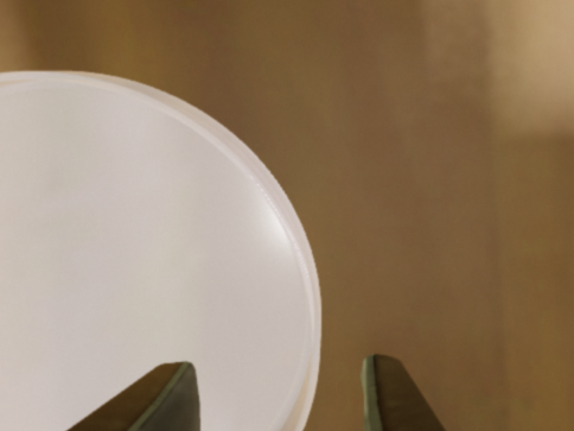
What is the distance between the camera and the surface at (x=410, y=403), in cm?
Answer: Roughly 7.1 centimetres
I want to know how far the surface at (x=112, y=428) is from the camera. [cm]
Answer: Roughly 6.9 centimetres
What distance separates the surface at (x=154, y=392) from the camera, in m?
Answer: Roughly 0.079 metres
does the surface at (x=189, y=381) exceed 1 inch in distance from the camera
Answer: Yep
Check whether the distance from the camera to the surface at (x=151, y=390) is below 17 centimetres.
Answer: Yep
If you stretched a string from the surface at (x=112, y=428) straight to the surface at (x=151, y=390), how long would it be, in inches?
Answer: Roughly 0.4 inches
